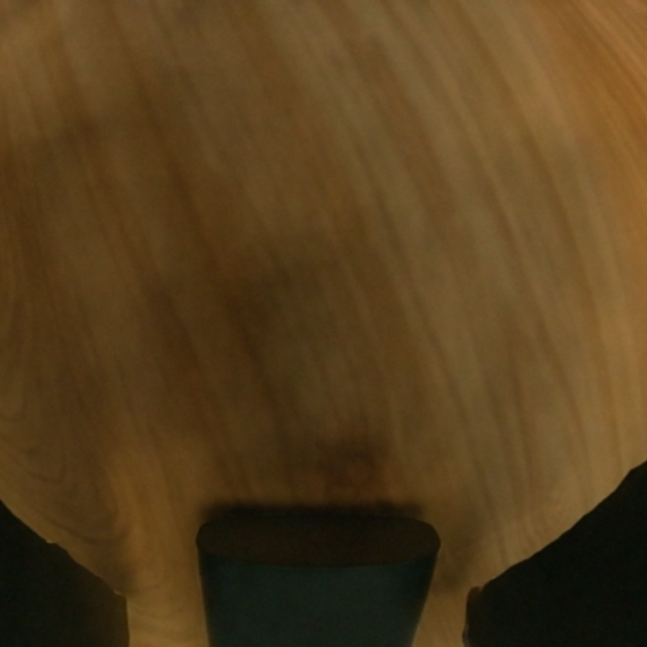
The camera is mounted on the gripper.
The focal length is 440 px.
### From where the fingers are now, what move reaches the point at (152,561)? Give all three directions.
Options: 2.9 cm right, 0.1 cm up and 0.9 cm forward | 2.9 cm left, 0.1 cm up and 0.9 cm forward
2.9 cm left, 0.1 cm up and 0.9 cm forward

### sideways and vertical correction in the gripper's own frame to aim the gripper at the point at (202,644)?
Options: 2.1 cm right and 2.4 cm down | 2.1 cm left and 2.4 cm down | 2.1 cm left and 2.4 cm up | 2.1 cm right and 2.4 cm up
2.1 cm left and 2.4 cm down

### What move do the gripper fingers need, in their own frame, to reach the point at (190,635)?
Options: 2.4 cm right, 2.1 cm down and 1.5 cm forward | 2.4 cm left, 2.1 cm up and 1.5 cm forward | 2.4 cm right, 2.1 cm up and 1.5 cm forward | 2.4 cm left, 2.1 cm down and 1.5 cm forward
2.4 cm left, 2.1 cm down and 1.5 cm forward

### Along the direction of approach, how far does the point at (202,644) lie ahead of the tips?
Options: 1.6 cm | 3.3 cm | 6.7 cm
1.6 cm

